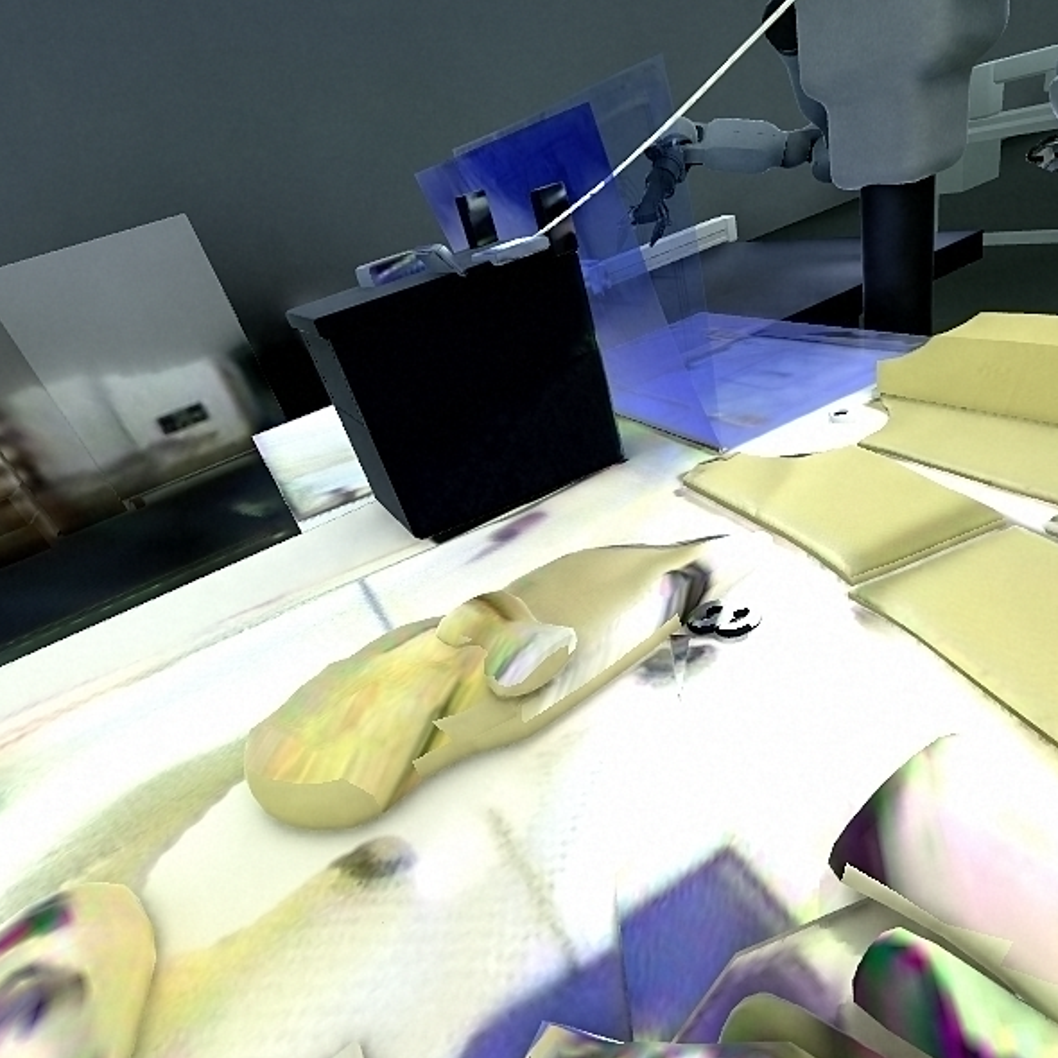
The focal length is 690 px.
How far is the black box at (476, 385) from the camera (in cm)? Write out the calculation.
Actual span: about 38.7 cm
Opposite edges: (421, 246), (522, 500)
Span in the image = sqrt((522 - 421)^2 + (500 - 246)^2) = 273 px
Distance = focal length * actual span / span in the image = 690 * 38.7 / 273 = 97.8 cm
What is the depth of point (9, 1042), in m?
0.455
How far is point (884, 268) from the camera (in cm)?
134.5
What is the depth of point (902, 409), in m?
1.006
